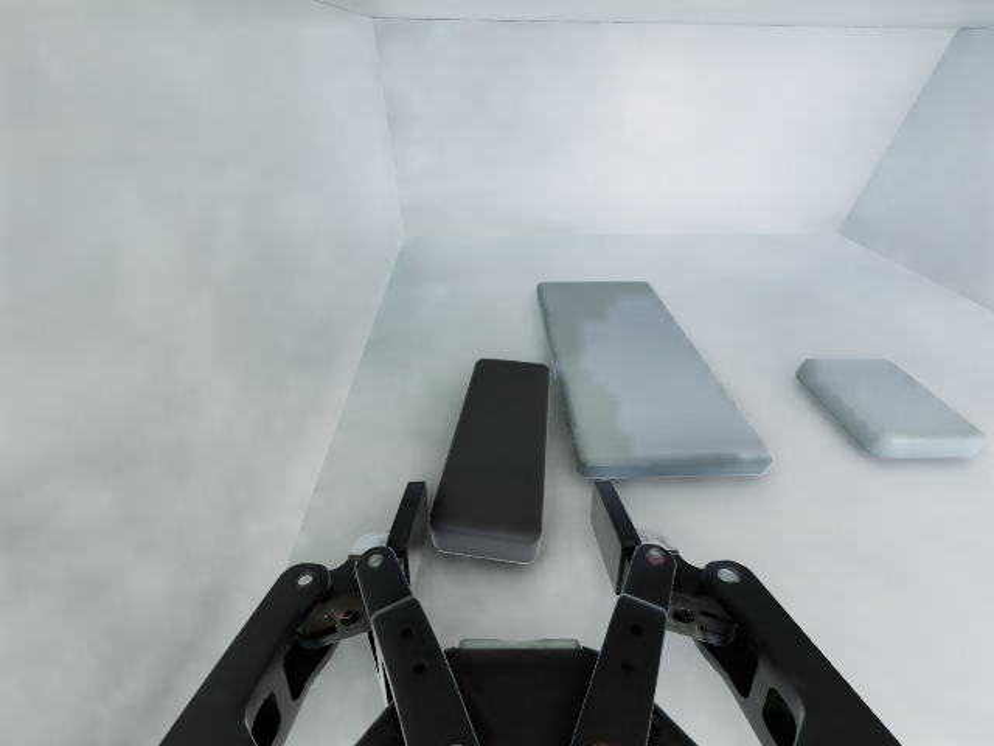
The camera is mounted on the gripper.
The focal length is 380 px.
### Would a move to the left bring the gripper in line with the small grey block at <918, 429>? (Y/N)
N

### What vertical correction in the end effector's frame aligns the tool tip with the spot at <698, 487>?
1.3 centimeters down

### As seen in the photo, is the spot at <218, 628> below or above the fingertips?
below

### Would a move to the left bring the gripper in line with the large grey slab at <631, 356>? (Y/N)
N

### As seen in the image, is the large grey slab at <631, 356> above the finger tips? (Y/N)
Y

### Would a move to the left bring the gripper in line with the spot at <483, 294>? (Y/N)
Y

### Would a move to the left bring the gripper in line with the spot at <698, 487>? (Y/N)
N

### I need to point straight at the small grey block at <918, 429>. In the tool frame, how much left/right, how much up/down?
21.3 centimeters to the right, then 1.0 centimeters up

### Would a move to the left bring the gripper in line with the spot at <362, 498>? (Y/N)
Y

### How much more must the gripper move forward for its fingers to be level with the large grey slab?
9.4 centimeters

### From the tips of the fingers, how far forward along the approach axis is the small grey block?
3.6 centimeters

